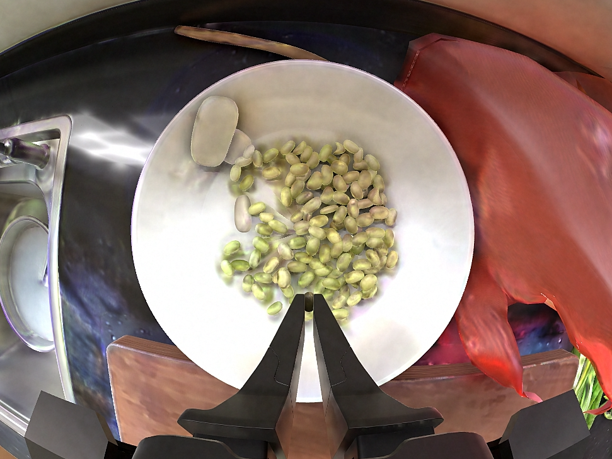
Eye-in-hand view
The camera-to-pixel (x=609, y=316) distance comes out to 7.4 cm.
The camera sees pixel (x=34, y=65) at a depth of 19.9 cm.
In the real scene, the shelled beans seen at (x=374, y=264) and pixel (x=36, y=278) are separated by 49.6 cm, point to point.
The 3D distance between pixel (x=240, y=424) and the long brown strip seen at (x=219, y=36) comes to 24.2 cm.
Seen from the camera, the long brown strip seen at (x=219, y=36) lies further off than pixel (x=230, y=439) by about 11.9 cm.
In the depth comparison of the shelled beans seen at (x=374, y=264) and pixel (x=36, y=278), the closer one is the shelled beans seen at (x=374, y=264).
